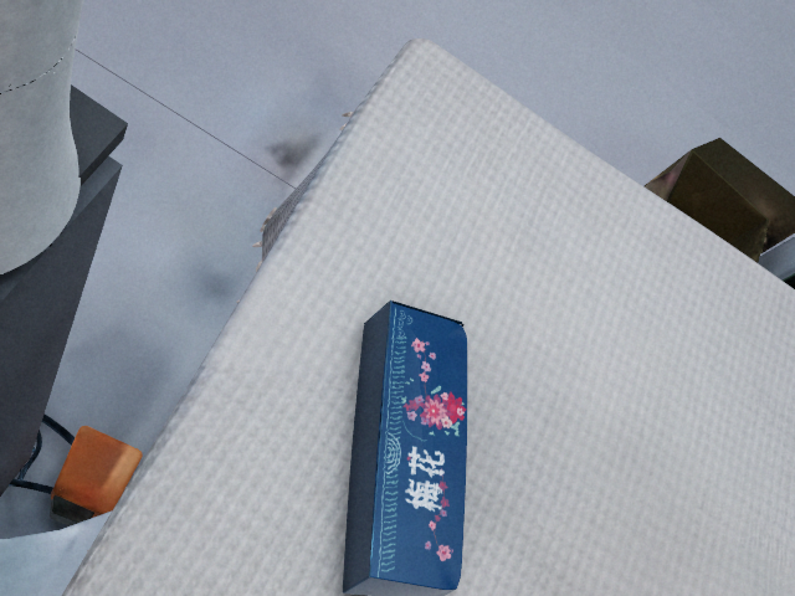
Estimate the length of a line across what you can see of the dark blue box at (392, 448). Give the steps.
Real span ≈ 6.7 cm
Edges: (351, 446), (466, 453)
Apparent span = √((466 - 351)² + (453 - 446)²) = 115 px
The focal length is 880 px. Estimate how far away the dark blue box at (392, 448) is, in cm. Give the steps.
Depth = focal length × real span / apparent span = 880 × 6.7 / 115 = 51.3 cm
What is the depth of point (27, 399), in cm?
77.9
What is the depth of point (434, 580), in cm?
46.4
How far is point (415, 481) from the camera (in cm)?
48.5
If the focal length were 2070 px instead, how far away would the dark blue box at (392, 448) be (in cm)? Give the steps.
Depth = focal length × real span / apparent span = 2070 × 6.7 / 115 = 120.6 cm
